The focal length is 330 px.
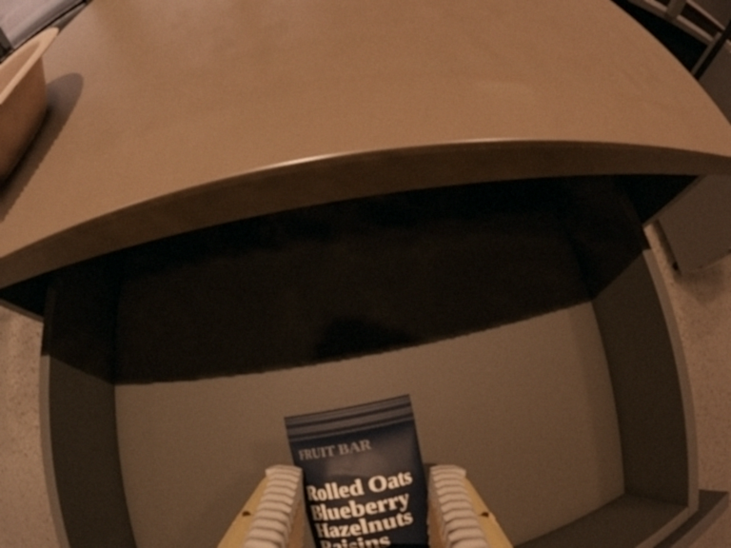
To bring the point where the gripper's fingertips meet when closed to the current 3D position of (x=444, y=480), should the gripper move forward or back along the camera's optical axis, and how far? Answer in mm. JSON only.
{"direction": "back", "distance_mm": 25}

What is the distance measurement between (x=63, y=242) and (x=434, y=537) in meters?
0.182

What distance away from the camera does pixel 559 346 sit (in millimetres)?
266

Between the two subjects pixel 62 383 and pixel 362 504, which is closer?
pixel 362 504

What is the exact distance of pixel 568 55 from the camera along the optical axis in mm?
123

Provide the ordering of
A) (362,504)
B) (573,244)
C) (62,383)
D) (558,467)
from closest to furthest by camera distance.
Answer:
(362,504) → (62,383) → (558,467) → (573,244)

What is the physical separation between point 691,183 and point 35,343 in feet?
6.368

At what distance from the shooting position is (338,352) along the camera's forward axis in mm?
267

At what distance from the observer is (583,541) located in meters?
0.160

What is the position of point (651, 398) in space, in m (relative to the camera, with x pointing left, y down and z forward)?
(-0.248, 0.108, 0.193)

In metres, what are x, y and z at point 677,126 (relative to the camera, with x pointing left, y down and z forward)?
(-0.174, -0.083, 0.110)

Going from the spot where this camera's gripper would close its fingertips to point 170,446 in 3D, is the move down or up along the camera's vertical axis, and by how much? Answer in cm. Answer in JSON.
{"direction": "down", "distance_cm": 5.2}

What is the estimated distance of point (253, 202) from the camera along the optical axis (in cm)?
10.2

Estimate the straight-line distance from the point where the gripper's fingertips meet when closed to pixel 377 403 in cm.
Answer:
4.4

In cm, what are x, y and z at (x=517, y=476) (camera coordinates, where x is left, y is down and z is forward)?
(-13.1, 17.4, 22.4)

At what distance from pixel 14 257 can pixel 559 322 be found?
1.290ft

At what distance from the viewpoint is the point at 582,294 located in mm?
285

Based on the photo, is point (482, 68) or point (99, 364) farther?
point (99, 364)

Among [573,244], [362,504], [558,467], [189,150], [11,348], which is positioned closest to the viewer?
[189,150]

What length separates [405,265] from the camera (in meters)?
0.296

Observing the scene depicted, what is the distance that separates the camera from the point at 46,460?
13.7 cm

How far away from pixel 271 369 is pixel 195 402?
8.0 cm

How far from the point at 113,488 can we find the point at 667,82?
563 millimetres

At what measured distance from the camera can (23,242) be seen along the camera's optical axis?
82 millimetres

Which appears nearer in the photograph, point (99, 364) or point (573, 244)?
point (99, 364)

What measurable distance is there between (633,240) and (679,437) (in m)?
0.173

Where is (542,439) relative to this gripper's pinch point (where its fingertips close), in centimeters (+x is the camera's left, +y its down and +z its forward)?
(-15.6, 4.2, 10.0)
